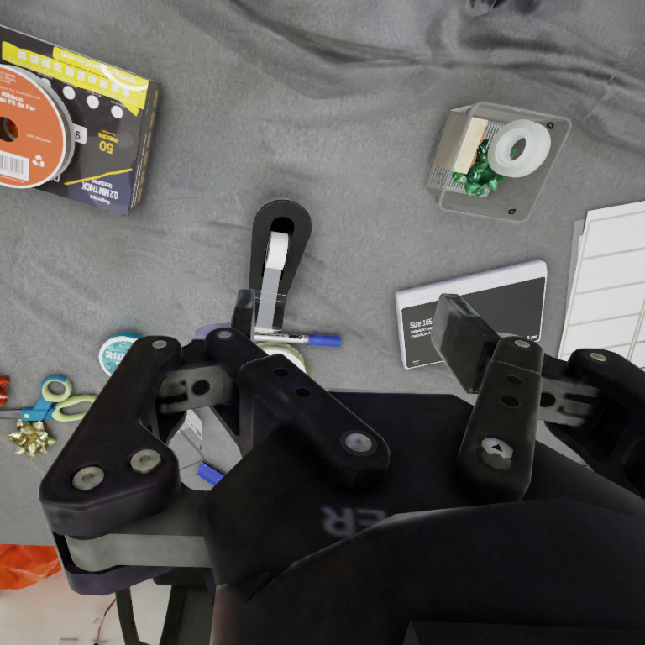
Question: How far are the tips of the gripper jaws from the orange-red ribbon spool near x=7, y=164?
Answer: 35.9 cm

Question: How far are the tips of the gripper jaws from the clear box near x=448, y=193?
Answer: 36.5 cm

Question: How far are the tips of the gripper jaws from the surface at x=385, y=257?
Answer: 37.2 cm

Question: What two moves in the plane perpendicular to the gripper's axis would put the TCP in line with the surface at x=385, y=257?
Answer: right by 11.1 cm and down by 8.9 cm

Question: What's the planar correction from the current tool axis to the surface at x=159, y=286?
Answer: left by 18.3 cm and down by 12.6 cm

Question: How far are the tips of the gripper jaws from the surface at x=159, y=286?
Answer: 39.7 cm

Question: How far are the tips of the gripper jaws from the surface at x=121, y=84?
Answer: 32.8 cm

